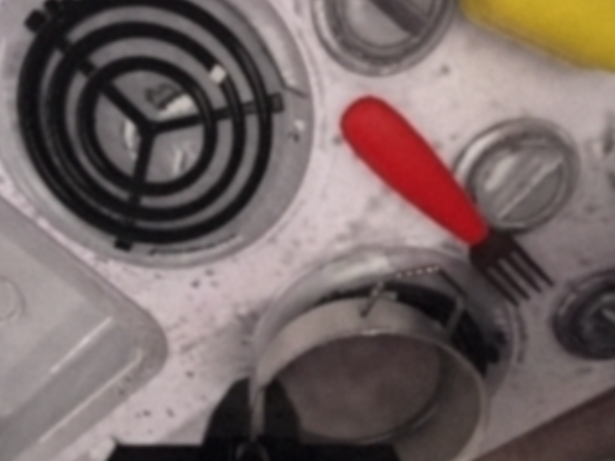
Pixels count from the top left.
Tell me how far into the scene the point at x=397, y=329 sits, measured from the camera.
a: 6.0 inches
b: 10.2 inches
a
Tell me how far into the scene the knob at x=590, y=307 sits, measured from the camera.
a: 13.1 inches
b: 7.9 inches
b
Tell me how far into the scene the red handled utensil at x=402, y=146 sits, measured from the camera.
a: 6.0 inches
b: 26.9 inches
c: 12.7 inches
a
